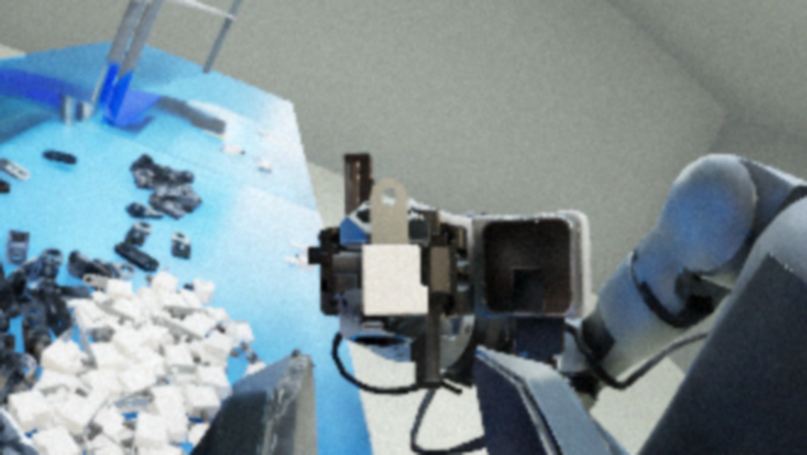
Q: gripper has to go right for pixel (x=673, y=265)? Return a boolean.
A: true
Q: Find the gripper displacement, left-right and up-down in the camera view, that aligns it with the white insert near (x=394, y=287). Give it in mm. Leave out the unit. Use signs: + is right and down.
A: (3, -5)
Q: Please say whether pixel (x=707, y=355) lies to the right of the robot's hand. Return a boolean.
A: true
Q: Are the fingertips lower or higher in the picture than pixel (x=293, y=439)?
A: higher
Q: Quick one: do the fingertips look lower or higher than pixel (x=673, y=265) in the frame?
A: lower
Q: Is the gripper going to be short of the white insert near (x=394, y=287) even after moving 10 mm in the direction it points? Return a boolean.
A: true
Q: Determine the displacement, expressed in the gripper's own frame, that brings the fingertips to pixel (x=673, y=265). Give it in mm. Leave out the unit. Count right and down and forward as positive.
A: (182, 40, 145)
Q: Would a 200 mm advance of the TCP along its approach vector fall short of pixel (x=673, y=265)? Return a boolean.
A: false
